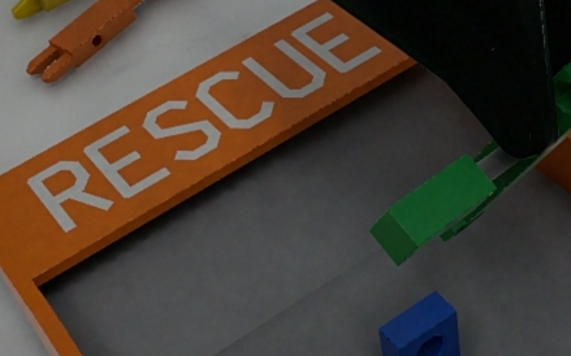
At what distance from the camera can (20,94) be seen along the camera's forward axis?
1.675ft

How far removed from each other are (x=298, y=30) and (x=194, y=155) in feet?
0.243

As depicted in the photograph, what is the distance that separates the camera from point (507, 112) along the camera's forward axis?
0.294 meters

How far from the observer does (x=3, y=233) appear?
0.388 metres

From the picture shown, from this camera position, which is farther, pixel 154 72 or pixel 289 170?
pixel 154 72

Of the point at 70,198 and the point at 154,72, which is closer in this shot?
the point at 70,198

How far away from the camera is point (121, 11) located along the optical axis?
52.3 centimetres

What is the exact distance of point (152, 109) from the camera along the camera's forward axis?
42.2 centimetres

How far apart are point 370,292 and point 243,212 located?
2.10 inches

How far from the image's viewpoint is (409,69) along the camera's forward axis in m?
0.438

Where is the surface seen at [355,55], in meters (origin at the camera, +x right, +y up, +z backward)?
(0.026, 0.046, -0.426)

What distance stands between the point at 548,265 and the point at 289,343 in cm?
8.9

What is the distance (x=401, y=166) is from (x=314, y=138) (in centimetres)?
3.3

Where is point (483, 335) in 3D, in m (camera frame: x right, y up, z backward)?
(0.062, -0.050, -0.368)

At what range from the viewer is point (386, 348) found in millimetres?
345

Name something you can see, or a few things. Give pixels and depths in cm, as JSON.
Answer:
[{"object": "orange rod", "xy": [103, 22], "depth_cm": 51.9}]

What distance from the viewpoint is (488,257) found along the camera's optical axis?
15.36 inches

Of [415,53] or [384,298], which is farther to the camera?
[384,298]
